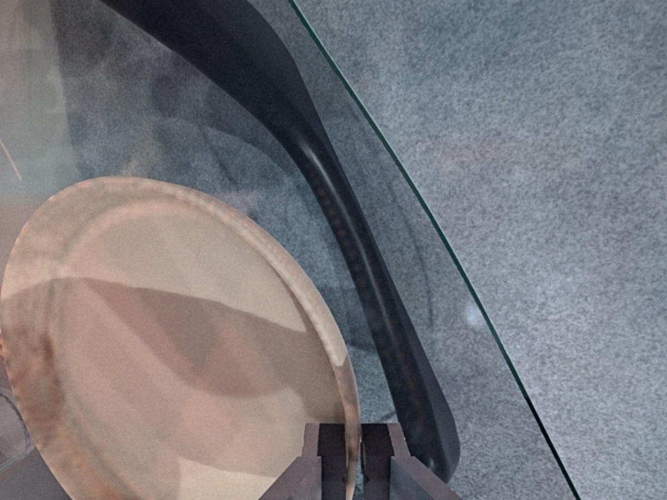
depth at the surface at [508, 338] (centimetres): 45.7
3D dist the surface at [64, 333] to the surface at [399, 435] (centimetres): 19.2
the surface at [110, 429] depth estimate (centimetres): 17.4
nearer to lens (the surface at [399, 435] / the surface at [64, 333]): surface at [399, 435]
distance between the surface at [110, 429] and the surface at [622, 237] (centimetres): 56.8
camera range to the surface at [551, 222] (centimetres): 41.3
